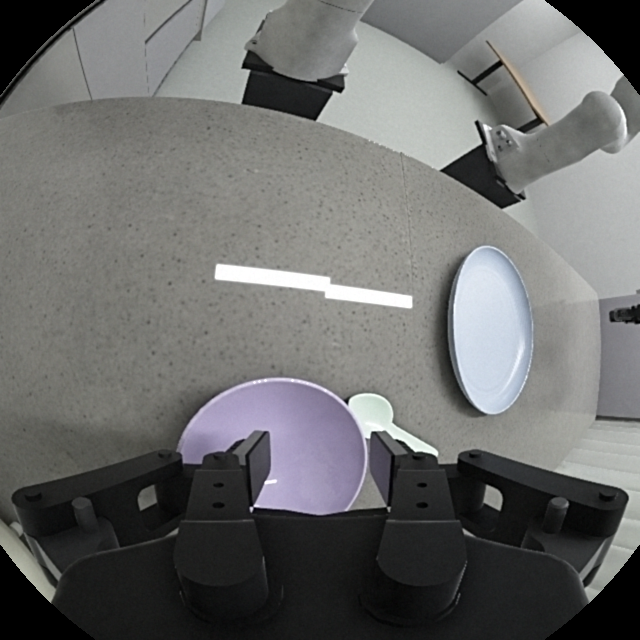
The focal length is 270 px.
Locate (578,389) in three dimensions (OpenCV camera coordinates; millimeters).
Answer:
(846, 227, 570)

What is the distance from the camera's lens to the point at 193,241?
199 mm

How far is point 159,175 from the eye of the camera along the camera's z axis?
0.616 feet

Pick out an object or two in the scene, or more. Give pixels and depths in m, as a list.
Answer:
- light blue plate [486, 281]: 0.337 m
- drawer [160, 67]: 0.707 m

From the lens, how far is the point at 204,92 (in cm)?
99.0

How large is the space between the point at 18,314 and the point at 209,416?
205 mm

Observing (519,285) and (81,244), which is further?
(519,285)

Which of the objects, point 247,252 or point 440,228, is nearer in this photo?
point 247,252

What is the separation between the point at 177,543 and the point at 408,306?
28.2cm

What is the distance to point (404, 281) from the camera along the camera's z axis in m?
0.278

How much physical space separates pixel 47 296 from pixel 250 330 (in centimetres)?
18.9

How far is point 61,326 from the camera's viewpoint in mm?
148

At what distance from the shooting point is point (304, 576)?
28 mm

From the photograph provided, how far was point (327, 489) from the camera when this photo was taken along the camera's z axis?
191 mm

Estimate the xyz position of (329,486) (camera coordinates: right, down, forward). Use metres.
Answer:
(0.008, 0.137, 0.192)

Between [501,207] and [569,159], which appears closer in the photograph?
[569,159]

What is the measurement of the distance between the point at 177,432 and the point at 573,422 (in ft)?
3.405

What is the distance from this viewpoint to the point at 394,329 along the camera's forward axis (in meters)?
0.268
